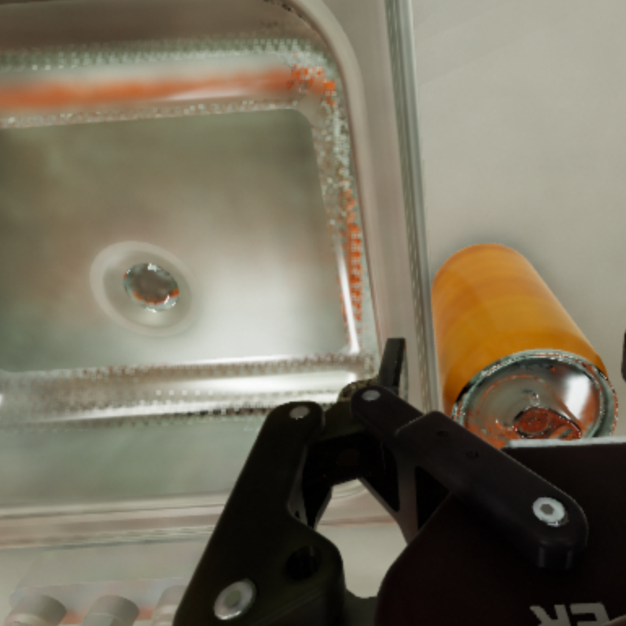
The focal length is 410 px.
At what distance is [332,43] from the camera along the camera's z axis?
0.566 ft

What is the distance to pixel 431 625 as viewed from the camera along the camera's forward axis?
0.060 m

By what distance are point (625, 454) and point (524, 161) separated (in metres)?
0.145

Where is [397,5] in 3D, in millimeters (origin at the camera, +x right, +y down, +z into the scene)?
(38, -129, 156)

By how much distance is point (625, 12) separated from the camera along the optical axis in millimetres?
130

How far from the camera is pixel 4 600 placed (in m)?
0.438

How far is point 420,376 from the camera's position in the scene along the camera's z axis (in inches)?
9.51

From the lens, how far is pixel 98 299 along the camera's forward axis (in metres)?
0.421

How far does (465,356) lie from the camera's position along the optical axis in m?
0.124

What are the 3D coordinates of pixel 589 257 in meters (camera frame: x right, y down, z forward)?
(0.148, -0.030, 0.181)

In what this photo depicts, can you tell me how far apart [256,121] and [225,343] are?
0.195 metres

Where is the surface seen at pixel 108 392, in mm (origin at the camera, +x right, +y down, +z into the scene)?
(-163, 66, 458)

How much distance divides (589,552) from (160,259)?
373 mm

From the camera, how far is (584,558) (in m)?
0.060

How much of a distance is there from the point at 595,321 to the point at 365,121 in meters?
0.165

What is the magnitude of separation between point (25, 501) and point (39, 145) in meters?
0.258

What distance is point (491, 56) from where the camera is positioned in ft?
0.508
